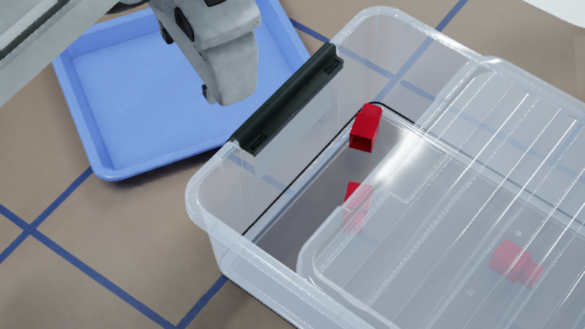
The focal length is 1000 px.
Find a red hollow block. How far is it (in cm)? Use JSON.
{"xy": [368, 116], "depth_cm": 133.2}
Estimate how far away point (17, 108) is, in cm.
138.3
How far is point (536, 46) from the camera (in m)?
1.446
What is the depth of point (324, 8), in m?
1.488
